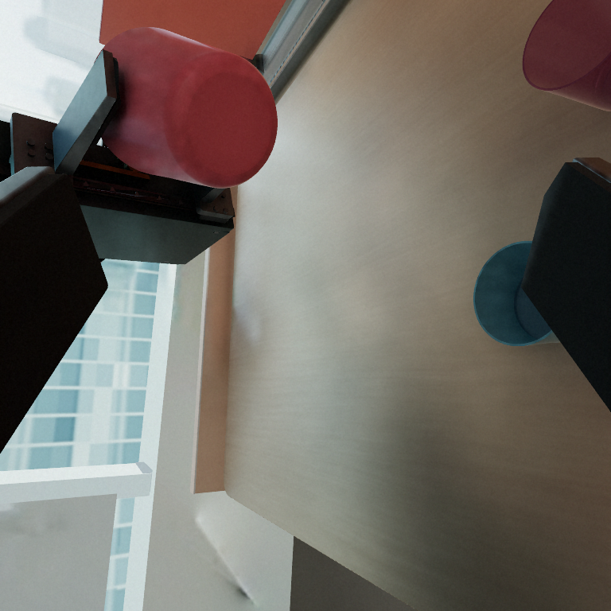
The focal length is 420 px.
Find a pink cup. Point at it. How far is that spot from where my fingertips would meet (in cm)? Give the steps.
Where the fingertips would meet: at (312, 230), depth ≈ 7.5 cm
Pink cup: at (184, 96), depth ≈ 17.0 cm
Forward = object depth − fingertip depth = 17.0 − 7.5 = 9.5 cm
Right of the fingertips ≈ -5.0 cm
Down from the fingertips ≈ -7.1 cm
Straight-line distance = √(forward² + right² + down²) = √(9.5² + (-5.0)² + (-7.1)²) = 12.9 cm
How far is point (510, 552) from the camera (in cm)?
37.5
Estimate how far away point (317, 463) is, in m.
0.667
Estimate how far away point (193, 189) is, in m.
0.295
